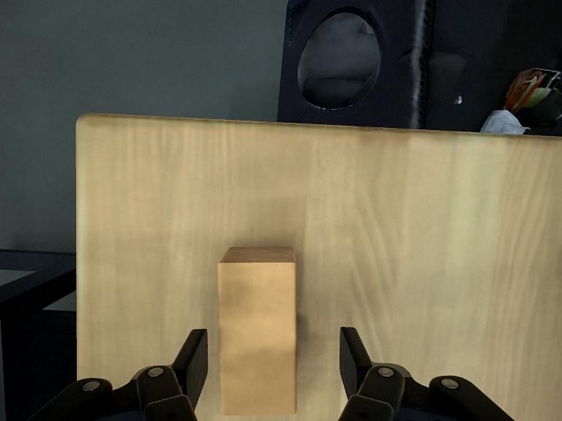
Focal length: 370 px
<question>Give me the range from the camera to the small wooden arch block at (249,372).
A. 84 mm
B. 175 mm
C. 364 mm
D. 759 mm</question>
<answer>B</answer>
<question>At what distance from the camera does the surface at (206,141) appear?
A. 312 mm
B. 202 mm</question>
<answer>B</answer>
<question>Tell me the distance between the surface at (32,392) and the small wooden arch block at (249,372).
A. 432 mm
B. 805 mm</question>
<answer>B</answer>
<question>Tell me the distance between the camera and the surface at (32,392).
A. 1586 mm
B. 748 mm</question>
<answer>B</answer>
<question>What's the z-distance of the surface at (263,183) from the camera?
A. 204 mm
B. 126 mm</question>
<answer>A</answer>
